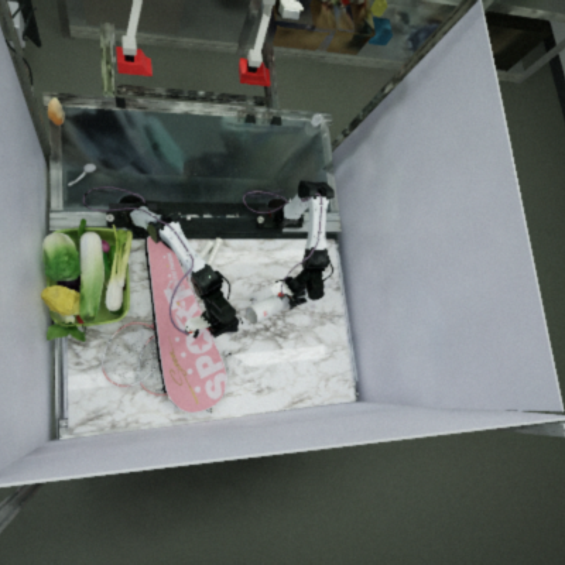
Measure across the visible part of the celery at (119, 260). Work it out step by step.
Actual size ≈ 30.4 cm
Edges: (114, 310), (123, 230)
Size in pixels = √((123 - 114)² + (310 - 230)²) = 81 px
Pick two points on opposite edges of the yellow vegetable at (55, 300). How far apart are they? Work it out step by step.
Actual size ≈ 11.5 cm
Edges: (42, 300), (78, 300)
Size in pixels = 78 - 42 = 36 px
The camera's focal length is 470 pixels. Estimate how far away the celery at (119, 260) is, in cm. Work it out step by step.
Depth = focal length · actual size / size in pixels = 470 · 30.4 / 81 = 176.4 cm
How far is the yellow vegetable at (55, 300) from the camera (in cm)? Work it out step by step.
Depth = focal length · actual size / size in pixels = 470 · 11.5 / 36 = 150.1 cm
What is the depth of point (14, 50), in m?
1.26
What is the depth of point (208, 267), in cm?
141.7
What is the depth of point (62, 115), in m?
1.81
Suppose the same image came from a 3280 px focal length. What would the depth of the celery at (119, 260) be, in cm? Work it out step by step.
Depth = focal length · actual size / size in pixels = 3280 · 30.4 / 81 = 1231.0 cm
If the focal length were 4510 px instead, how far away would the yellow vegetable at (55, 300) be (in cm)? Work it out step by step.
Depth = focal length · actual size / size in pixels = 4510 · 11.5 / 36 = 1440.7 cm
